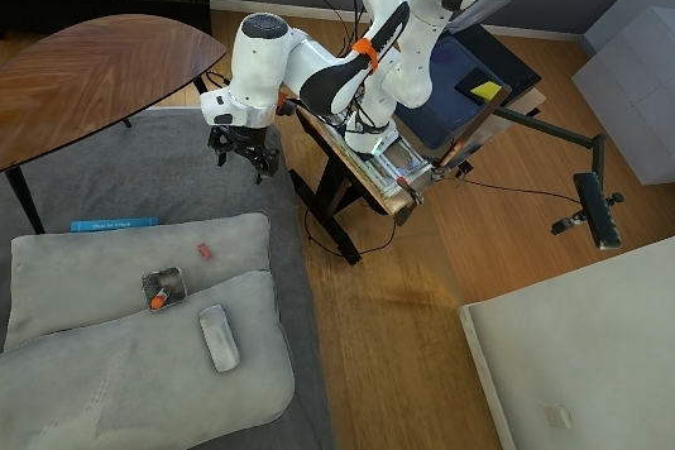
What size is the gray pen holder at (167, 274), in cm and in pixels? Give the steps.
True size ≈ 10.0 cm
Edges: (158, 270), (169, 305)
Apparent size = √((169 − 158)² + (305 − 270)²) = 37 px
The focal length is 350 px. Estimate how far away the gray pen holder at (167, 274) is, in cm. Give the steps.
Distance from the camera = focal length × true size / apparent size = 350 × 10.0 / 37 = 94.6 cm
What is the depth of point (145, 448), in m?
0.82
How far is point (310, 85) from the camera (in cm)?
58.3
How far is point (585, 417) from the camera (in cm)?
127.6
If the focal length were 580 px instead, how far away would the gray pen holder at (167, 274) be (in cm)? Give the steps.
Distance from the camera = focal length × true size / apparent size = 580 × 10.0 / 37 = 156.8 cm
